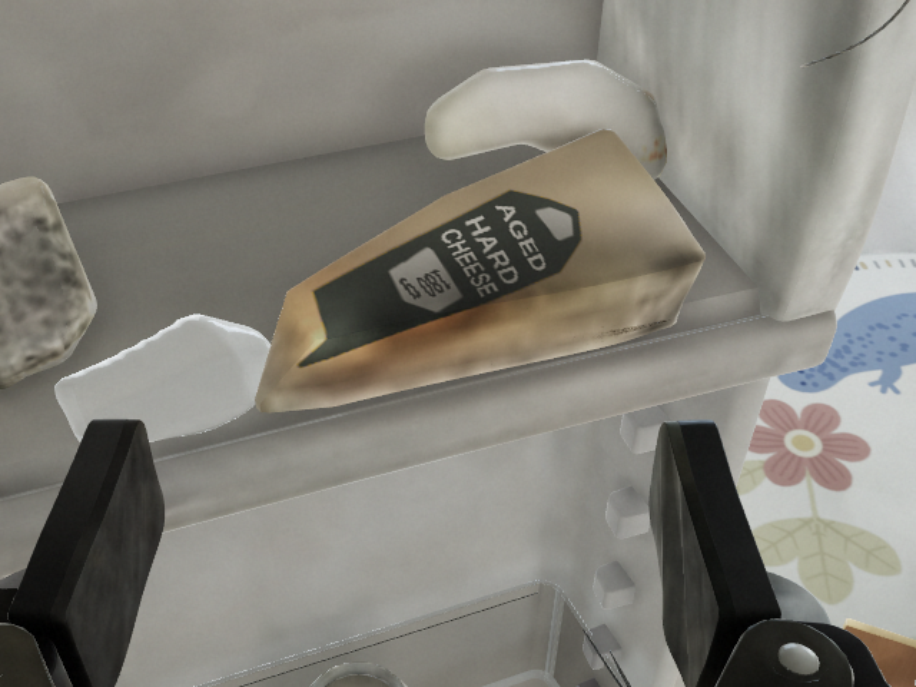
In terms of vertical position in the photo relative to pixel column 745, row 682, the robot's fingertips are further up.
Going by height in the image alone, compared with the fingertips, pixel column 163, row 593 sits lower.
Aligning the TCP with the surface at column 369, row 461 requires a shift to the left.
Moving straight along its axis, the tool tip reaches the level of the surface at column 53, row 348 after 9 cm.
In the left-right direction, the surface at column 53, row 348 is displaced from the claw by 10 cm to the left.
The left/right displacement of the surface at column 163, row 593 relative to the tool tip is 13 cm to the left.
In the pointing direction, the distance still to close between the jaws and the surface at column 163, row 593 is 18 cm.
